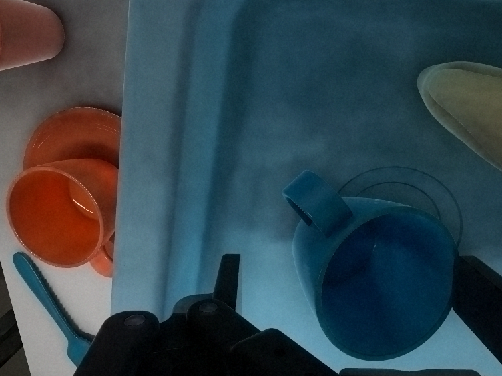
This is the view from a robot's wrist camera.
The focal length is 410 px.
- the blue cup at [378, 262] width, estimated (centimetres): 6
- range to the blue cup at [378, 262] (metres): 0.19
